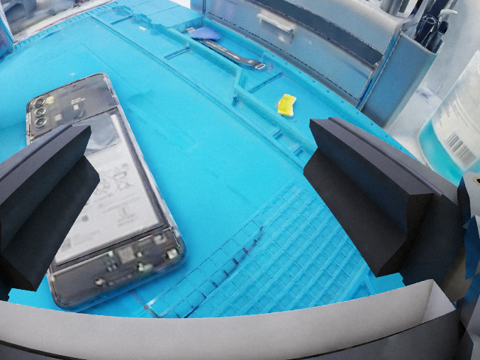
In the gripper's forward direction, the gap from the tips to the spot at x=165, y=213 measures 1.6 cm.
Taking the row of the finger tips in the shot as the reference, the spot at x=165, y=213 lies below it.
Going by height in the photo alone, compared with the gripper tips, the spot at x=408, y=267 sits lower.
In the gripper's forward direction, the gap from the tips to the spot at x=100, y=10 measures 27.4 cm.
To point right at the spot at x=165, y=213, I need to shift 1.8 cm left and 4.5 cm down.
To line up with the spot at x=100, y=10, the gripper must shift left.
